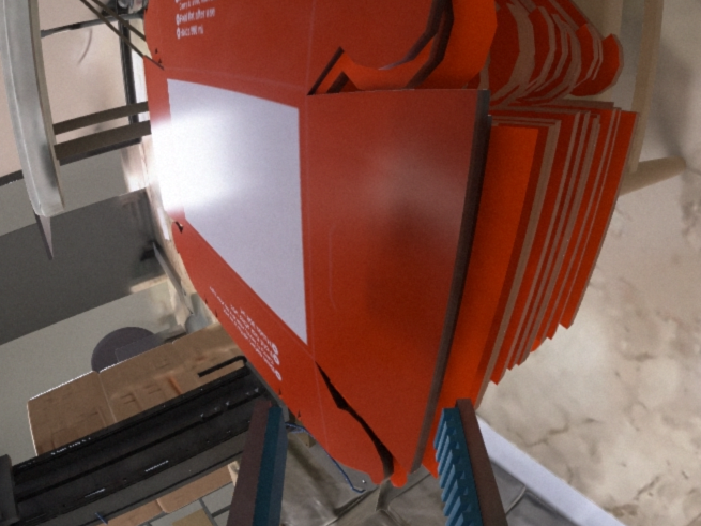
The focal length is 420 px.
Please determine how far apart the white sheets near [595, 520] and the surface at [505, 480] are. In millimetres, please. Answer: 265 mm
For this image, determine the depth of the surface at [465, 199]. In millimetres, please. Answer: 89 mm
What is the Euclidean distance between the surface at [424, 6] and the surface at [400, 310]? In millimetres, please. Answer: 81 mm
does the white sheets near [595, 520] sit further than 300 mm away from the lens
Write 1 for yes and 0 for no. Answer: 1
